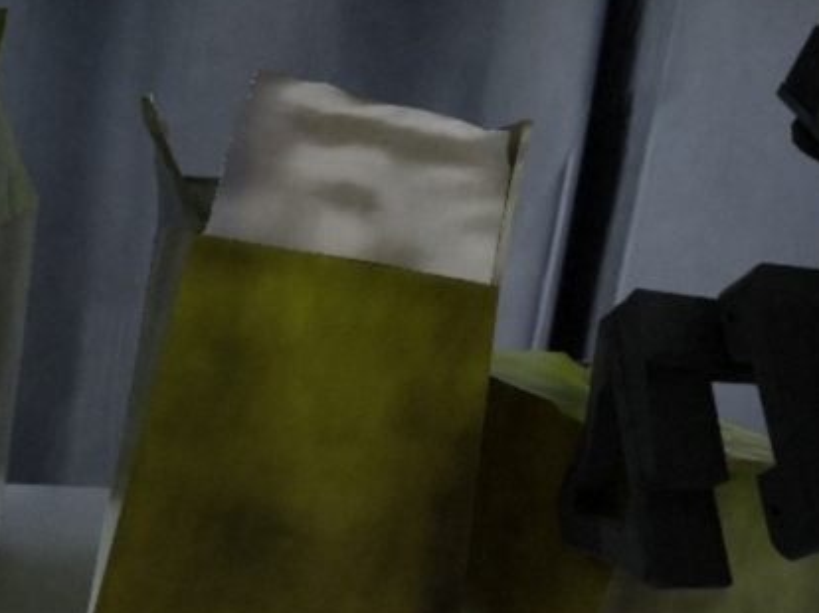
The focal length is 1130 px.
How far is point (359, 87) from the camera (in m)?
0.600
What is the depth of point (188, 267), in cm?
27.2
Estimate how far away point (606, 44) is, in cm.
63.0
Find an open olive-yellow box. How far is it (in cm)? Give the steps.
Pixel: (323, 511)
Endpoints: (128, 400), (480, 445)
Span in pixels = sqrt((480 - 128)**2 + (445 - 400)**2) = 355 px
Physical span ~ 9.6 cm
Distance = focal length * physical span / span in pixels = 1130 * 9.6 / 355 = 30.6 cm
